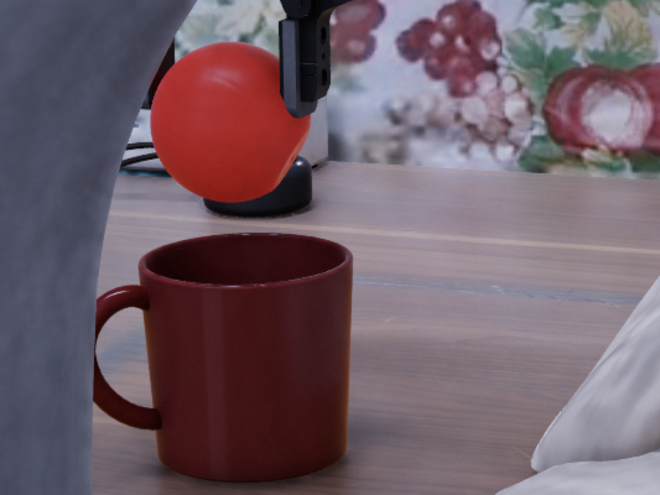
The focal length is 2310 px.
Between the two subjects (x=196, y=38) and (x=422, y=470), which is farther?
(x=196, y=38)

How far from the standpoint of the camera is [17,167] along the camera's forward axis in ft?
1.07

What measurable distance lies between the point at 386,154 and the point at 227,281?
0.52 metres

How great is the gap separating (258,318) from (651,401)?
15.3 centimetres

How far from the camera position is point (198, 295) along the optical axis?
878 millimetres

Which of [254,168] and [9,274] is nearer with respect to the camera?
[9,274]

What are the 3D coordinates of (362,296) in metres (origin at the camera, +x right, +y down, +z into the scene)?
(0.016, 0.025, 1.161)

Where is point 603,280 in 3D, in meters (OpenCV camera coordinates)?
(0.139, 0.017, 1.179)

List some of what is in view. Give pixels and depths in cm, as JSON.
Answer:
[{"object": "red ball", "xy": [212, 114], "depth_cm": 86.7}, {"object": "red cup", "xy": [266, 321], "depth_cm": 87.9}]

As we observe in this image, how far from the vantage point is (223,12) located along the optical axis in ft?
4.93

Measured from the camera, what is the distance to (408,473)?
907 mm

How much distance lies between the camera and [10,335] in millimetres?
341

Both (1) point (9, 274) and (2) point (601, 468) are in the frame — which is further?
(2) point (601, 468)

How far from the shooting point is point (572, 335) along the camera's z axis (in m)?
1.08

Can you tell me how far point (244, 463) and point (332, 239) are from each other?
15.48 inches

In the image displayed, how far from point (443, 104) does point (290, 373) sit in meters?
0.58

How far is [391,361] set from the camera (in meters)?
1.05

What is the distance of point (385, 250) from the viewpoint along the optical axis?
4.100 ft
